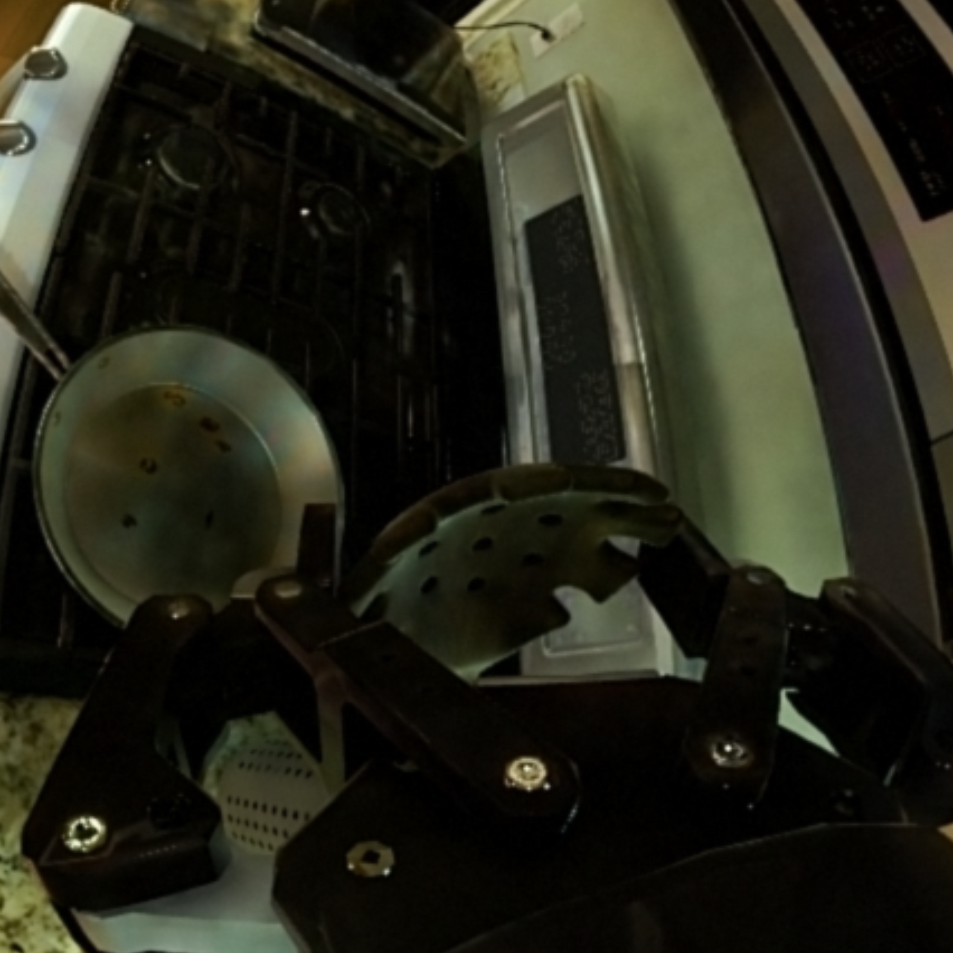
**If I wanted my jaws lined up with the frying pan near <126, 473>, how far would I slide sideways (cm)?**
Left by 22.7 centimetres.

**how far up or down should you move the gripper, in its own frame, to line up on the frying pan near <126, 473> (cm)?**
Down by 11.8 centimetres.

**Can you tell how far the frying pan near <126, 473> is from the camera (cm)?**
Approx. 53.4 centimetres.

